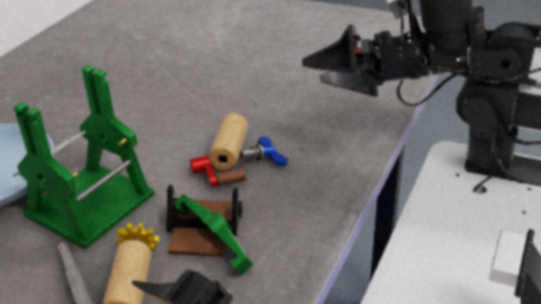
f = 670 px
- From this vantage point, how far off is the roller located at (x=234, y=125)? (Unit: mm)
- 959 millimeters
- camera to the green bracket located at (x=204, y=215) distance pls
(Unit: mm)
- 805 millimeters
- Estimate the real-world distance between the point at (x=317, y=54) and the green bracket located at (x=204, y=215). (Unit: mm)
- 252 millimeters
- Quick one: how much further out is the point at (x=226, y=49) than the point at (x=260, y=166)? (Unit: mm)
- 300 millimeters
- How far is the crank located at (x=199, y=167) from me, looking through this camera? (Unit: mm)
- 919 millimeters
